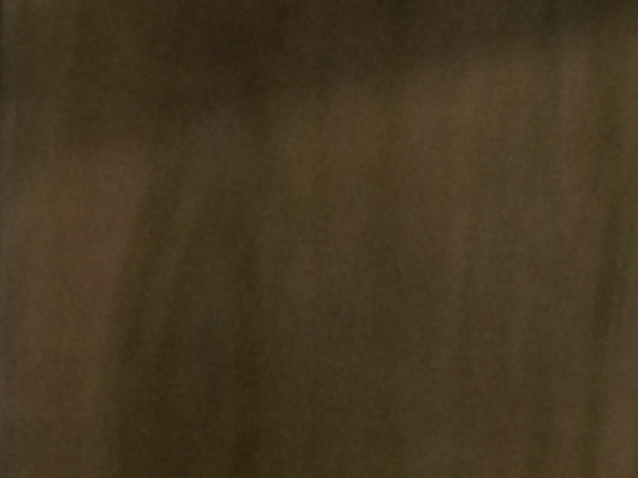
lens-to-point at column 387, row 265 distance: 1.4 meters
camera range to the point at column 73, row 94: 1.3 meters
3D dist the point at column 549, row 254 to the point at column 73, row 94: 0.2 meters
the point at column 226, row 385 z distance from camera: 1.4 meters
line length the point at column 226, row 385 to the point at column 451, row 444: 0.1 meters
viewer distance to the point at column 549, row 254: 1.4 meters
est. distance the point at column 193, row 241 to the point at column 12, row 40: 0.1 meters
